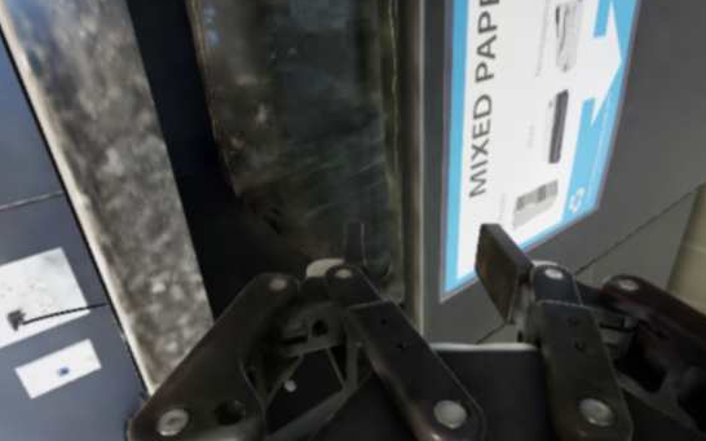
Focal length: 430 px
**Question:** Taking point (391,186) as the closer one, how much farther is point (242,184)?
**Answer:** 28.5 centimeters

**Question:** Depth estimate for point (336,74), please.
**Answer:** 66.7 centimeters

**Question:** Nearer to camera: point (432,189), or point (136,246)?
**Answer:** point (136,246)

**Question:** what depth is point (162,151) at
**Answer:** 16.1 centimeters

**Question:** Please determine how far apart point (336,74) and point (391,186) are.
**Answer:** 39.1 centimeters

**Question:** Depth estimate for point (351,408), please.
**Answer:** 8.4 centimeters

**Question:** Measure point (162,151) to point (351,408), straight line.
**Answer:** 12.2 centimeters

